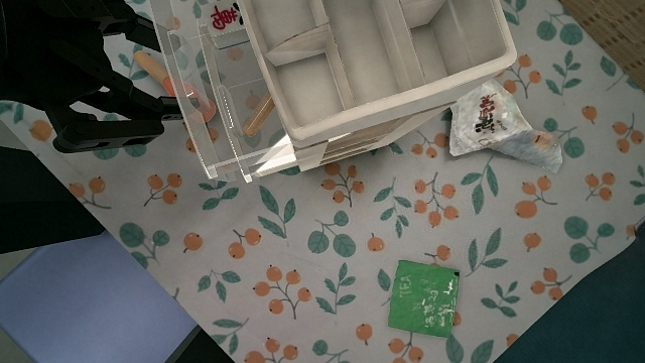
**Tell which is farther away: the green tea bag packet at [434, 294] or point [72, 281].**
point [72, 281]

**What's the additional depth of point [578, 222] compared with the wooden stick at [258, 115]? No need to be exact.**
about 16 centimeters

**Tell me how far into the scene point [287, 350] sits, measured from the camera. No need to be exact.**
about 38 centimeters

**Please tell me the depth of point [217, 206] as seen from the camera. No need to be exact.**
about 38 centimeters

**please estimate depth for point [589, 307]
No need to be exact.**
about 41 centimeters

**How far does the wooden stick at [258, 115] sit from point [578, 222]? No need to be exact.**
about 49 centimeters

